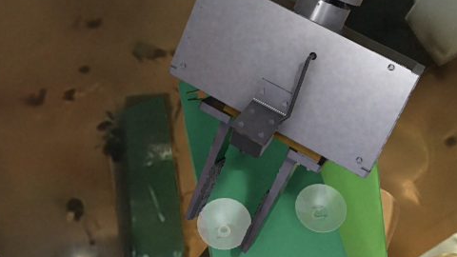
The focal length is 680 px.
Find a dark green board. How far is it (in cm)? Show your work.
Position in the image: (141, 229)
Edges: (117, 214), (178, 203)
Size in pixels = sqrt((178 - 117)^2 + (214 - 203)^2) = 62 px
True size: about 13.8 cm
Distance from the camera = focal length * true size / size in pixels = 680 * 13.8 / 62 = 151.4 cm
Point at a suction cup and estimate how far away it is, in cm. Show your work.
Position in the image: (218, 217)
Edges: (211, 246), (234, 200)
Size in pixels = sqrt((234 - 211)^2 + (246 - 200)^2) = 51 px
True size: about 4.2 cm
Distance from the camera = focal length * true size / size in pixels = 680 * 4.2 / 51 = 56.0 cm
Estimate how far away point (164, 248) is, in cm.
147.5
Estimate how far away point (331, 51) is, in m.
0.464
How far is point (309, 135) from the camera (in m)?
0.479
